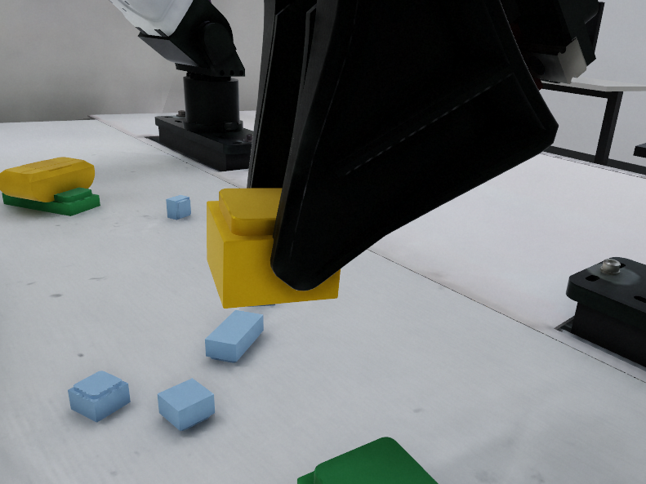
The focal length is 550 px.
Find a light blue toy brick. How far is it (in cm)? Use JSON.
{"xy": [90, 396], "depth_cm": 22.0}
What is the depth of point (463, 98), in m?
0.128
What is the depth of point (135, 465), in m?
0.203
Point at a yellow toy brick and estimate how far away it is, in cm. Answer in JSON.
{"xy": [33, 177], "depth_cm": 41.7}
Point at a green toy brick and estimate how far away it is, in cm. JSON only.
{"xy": [76, 203], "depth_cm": 43.8}
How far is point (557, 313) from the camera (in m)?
0.347
